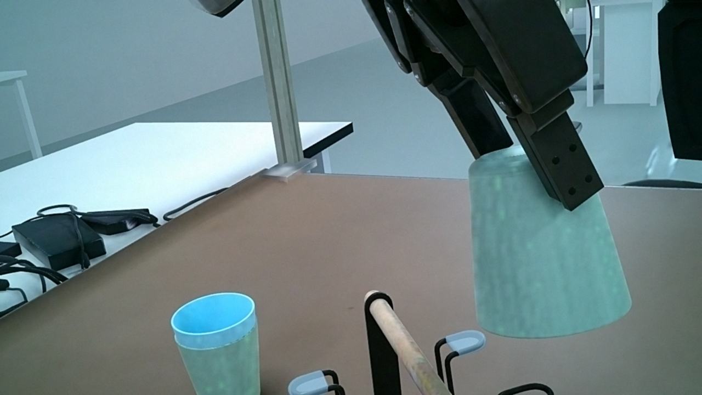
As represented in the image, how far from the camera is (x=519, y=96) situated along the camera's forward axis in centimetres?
25.5

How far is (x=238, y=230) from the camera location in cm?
111.2

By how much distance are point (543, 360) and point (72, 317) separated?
0.589 meters

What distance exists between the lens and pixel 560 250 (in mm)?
315

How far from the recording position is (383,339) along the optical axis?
471 mm

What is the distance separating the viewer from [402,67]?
0.379 m

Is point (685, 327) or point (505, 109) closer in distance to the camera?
point (505, 109)

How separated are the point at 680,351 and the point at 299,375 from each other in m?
0.373

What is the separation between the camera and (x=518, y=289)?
0.322 m

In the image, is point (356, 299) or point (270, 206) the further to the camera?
point (270, 206)

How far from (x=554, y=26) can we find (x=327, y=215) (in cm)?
89.6

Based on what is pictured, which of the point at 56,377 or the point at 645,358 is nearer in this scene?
the point at 645,358

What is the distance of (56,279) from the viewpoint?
971 millimetres

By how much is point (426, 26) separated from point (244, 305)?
0.441 metres

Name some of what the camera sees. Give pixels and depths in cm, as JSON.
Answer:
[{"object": "pale green cup", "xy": [530, 255], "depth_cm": 31.8}, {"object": "black wire rack", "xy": [385, 362], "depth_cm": 47.7}, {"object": "blue cup", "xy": [234, 314], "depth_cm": 67.7}, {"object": "big adapter", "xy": [55, 250], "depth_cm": 106.3}]

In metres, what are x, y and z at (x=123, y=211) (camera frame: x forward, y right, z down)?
(1.225, -0.404, 0.025)

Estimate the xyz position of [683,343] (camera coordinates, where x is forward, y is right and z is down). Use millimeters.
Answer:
(675, 325, 143)

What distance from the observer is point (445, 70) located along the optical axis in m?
0.363
